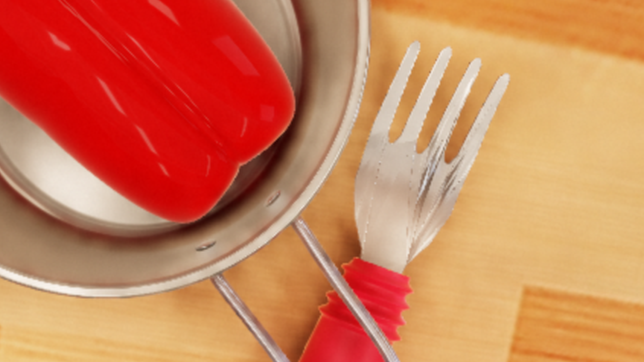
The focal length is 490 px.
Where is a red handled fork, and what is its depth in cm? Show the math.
Pixel: (399, 230)
Opposite edges: (357, 169), (453, 209)
Apparent size = √((453 − 357)² + (209 − 169)²) = 104 px
Real size ≈ 2.6 cm
Depth = focal length × real size / apparent size = 490 × 2.6 / 104 = 12.2 cm
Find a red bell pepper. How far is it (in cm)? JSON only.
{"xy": [131, 95], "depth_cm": 8.0}
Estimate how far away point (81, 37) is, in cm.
7.8
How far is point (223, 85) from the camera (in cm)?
8.2
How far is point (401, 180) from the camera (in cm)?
12.5
